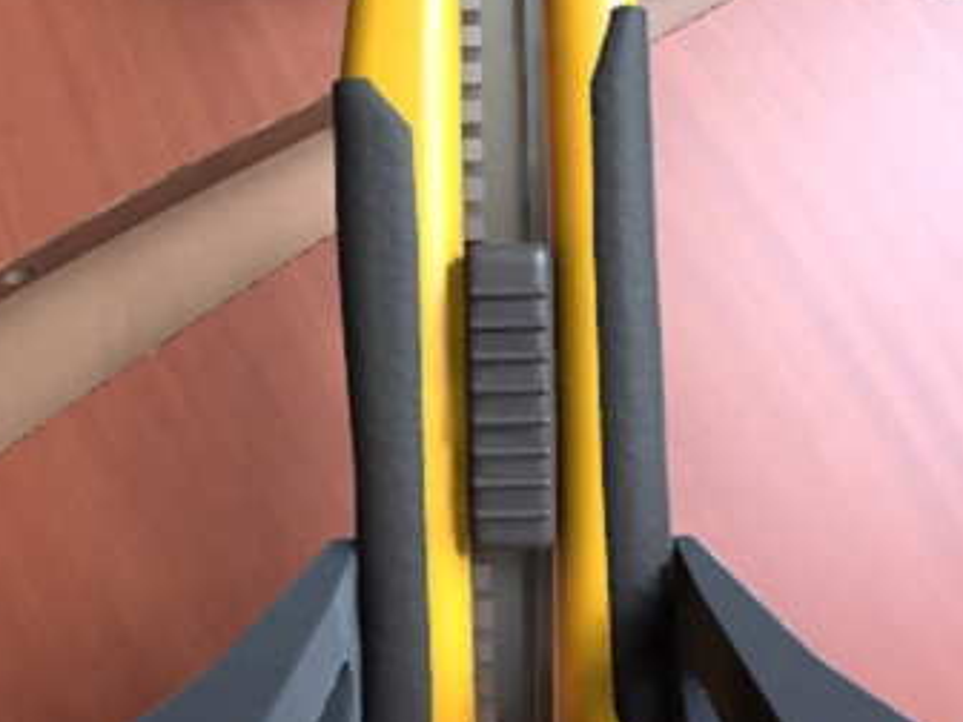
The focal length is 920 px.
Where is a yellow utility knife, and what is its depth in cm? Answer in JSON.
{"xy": [457, 428], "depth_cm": 10.2}
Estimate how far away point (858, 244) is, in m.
0.196
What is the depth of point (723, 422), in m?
0.188
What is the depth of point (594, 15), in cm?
10.1
